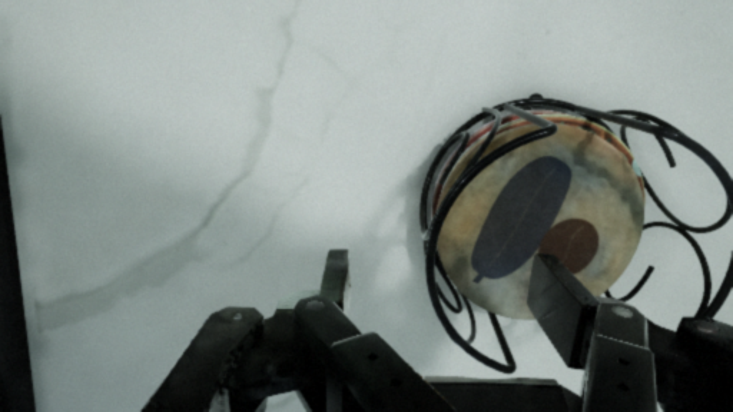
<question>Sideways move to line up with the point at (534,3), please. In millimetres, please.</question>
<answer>57 right</answer>
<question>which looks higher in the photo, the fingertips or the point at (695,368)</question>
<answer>the fingertips</answer>
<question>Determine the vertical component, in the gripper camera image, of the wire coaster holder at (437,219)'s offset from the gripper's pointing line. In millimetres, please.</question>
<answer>18 up</answer>
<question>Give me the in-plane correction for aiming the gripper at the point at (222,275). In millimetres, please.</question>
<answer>111 left; 48 down</answer>
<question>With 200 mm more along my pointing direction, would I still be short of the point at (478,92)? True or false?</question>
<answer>false</answer>
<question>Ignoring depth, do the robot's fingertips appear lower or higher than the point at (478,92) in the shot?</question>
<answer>lower</answer>
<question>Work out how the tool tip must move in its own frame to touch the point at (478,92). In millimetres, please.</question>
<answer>33 right; 58 up; 88 forward</answer>
